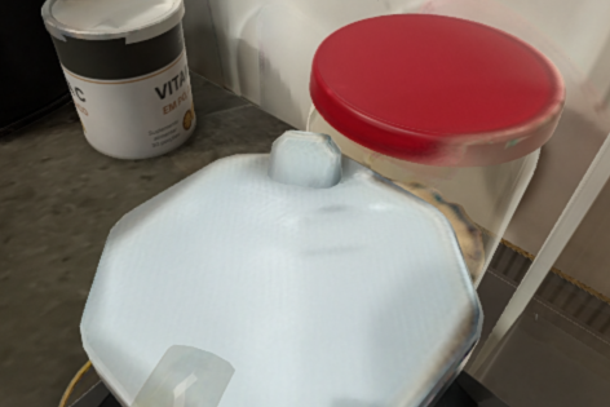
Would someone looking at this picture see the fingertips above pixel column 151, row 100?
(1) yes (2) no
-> (2)
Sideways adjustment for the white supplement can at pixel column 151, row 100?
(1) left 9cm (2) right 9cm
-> (1)
